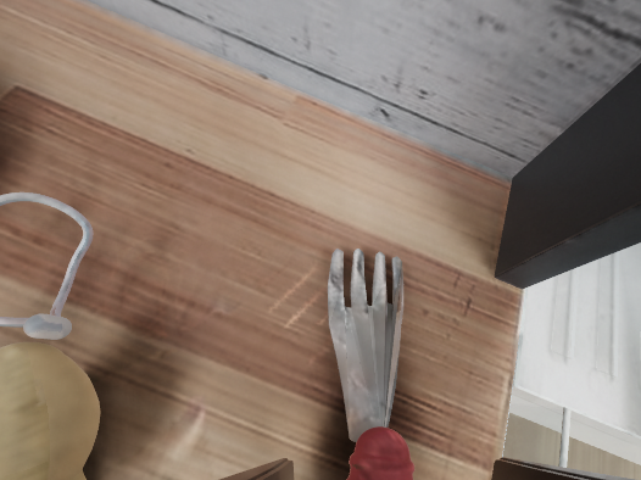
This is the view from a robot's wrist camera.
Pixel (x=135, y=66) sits 14 centimetres from the camera.
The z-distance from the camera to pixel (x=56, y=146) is 12 centimetres.
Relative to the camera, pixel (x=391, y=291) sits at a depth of 11 centimetres.
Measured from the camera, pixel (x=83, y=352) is 10 centimetres away.
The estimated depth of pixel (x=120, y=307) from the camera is 10 centimetres.
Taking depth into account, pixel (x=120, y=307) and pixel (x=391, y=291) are 9 centimetres apart.
